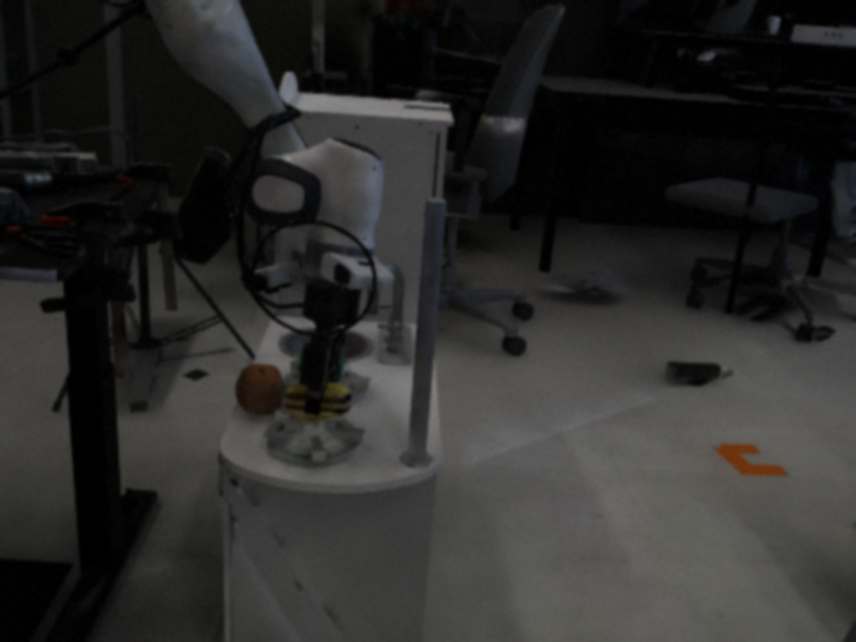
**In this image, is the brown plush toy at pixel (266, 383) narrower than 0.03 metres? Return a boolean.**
false

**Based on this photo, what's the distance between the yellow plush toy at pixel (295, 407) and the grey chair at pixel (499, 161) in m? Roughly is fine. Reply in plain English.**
It comes to 1.7 metres.

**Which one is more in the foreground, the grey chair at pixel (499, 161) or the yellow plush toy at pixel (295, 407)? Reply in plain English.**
Should be the yellow plush toy.

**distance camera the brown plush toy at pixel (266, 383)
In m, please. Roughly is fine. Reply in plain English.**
I'd estimate 1.2 metres.

